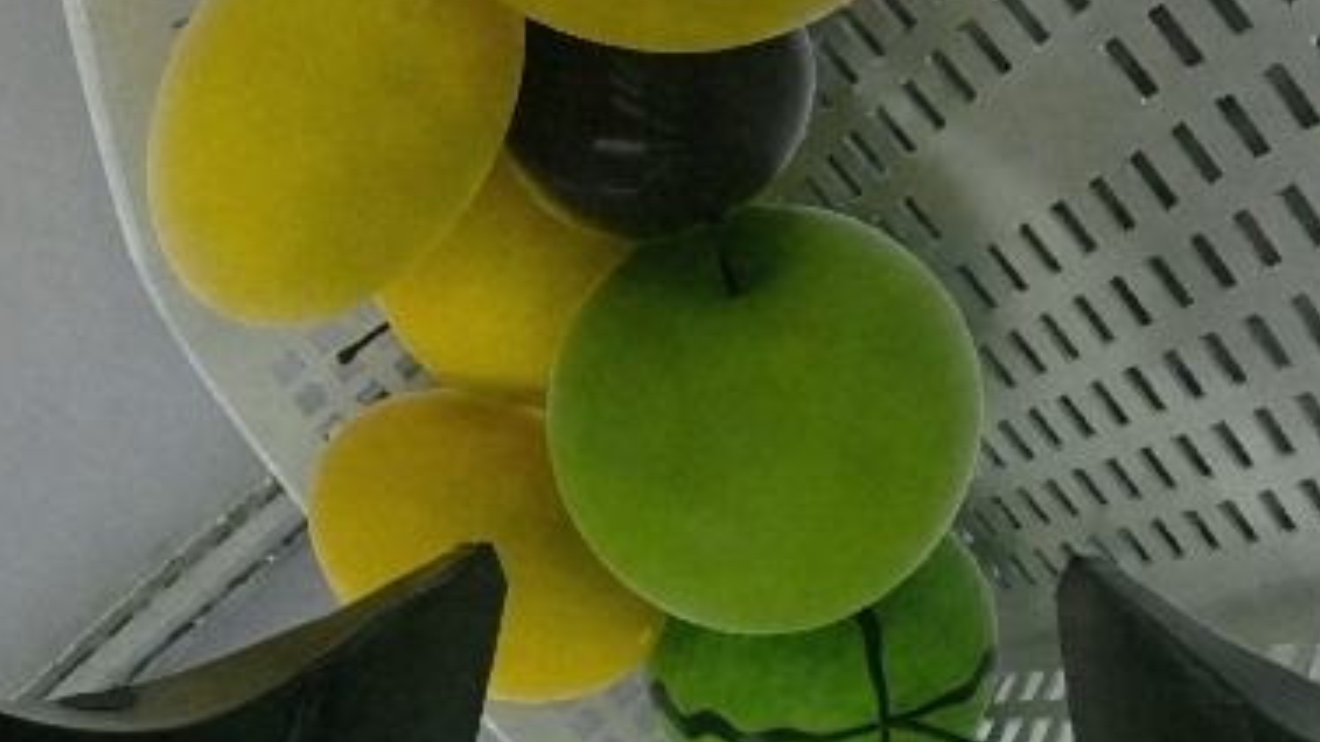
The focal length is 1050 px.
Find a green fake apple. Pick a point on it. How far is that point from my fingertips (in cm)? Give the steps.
Where the fingertips would meet: pixel (777, 546), depth ≈ 14.4 cm
Green fake apple: pixel (726, 491), depth ≈ 15.5 cm
Ahead = object depth − fingertip depth = 15.5 − 14.4 = 1.1 cm
Right of the fingertips ≈ -0.8 cm
Down from the fingertips ≈ -0.7 cm
Total distance = √(ahead² + right² + down²) = √(1.1² + (-0.8)² + (-0.7)²) = 1.5 cm
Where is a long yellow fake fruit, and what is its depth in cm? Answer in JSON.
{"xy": [323, 187], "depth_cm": 10.9}
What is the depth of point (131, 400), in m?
0.295
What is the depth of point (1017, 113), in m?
0.161
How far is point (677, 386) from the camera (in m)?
0.156
